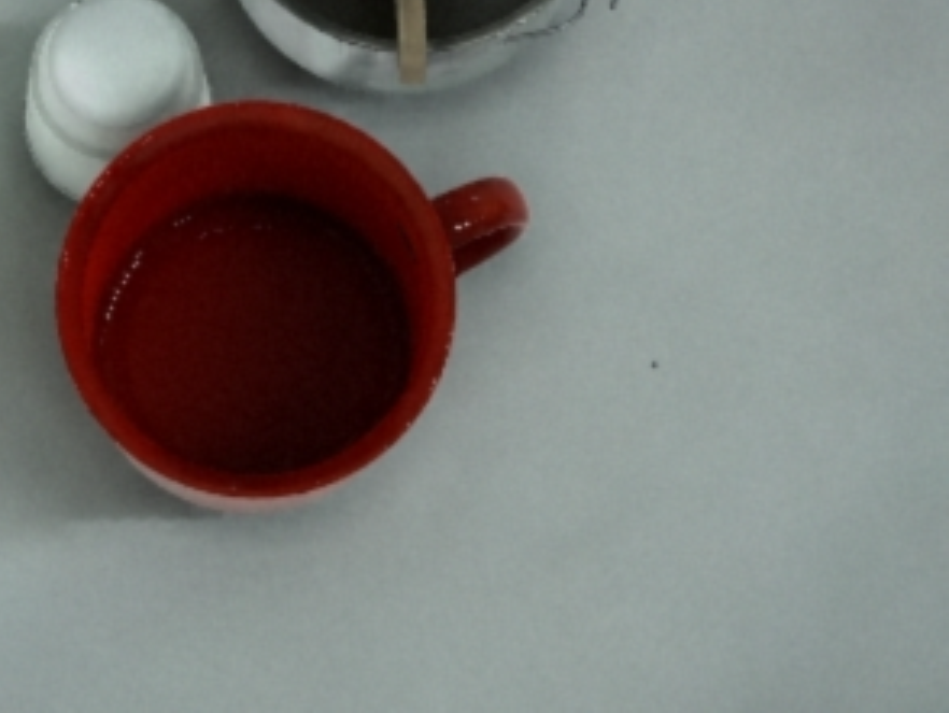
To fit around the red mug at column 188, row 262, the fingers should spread 0.3 feet.
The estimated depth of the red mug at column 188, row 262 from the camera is 4.3 feet.
